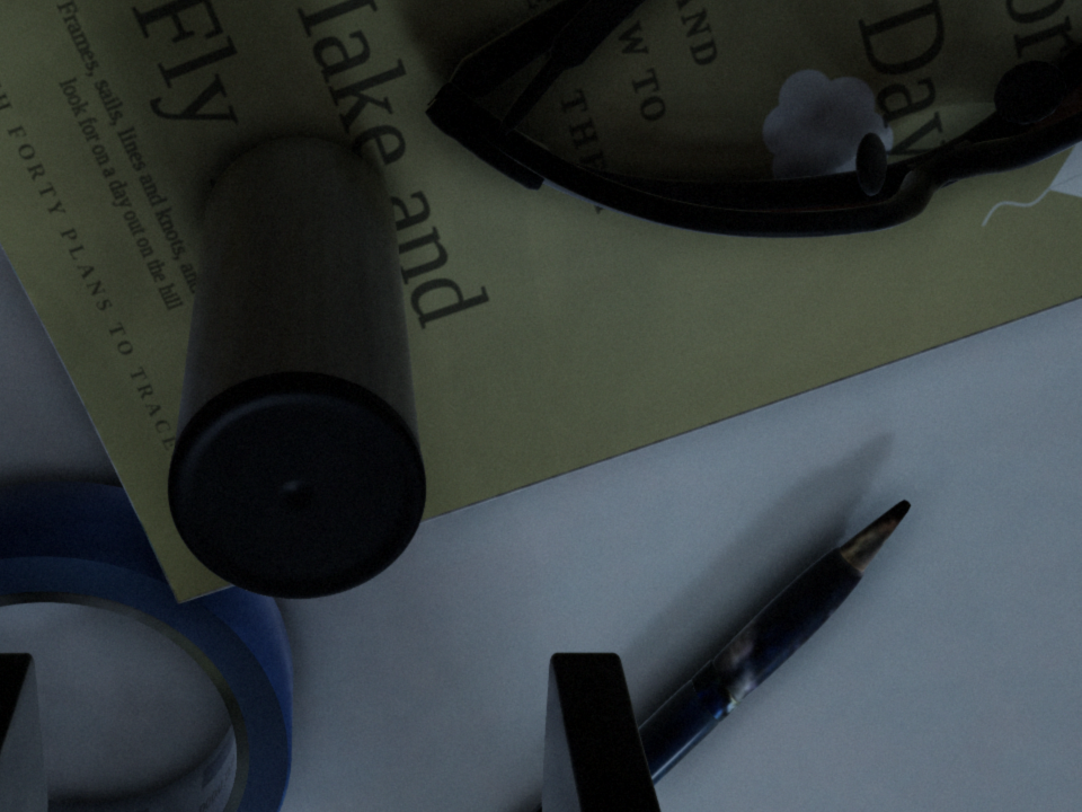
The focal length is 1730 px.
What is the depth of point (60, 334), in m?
0.29
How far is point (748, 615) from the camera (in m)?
0.36
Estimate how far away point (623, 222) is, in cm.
27.9
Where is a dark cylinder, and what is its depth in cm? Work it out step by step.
Location: (277, 466)
Endpoints: (184, 368), (411, 368)
Size in the image = 411 - 184 = 227 px
True size ≈ 2.9 cm
Depth = focal length * true size / size in the image = 1730 * 2.9 / 227 = 22.1 cm
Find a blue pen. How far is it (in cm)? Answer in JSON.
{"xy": [795, 619], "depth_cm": 34.9}
